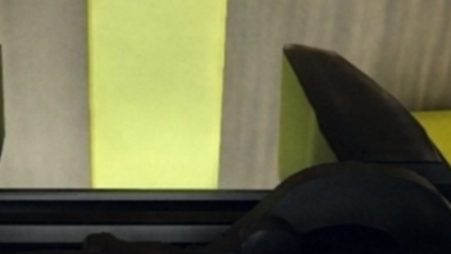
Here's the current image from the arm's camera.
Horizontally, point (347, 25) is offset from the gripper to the right.
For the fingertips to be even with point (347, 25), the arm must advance 3.8 centimetres.
